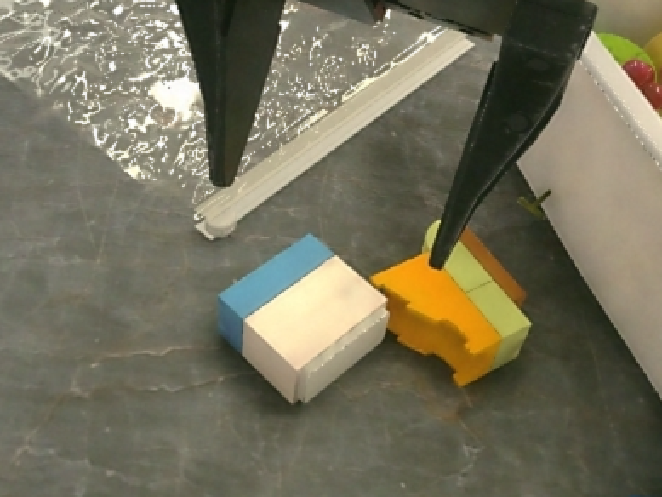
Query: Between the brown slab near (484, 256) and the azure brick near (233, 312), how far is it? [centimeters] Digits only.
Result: 13.8
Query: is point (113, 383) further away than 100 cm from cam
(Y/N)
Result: N
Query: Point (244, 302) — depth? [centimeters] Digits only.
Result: 45.1
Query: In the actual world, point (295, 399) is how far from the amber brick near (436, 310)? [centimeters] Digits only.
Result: 8.3
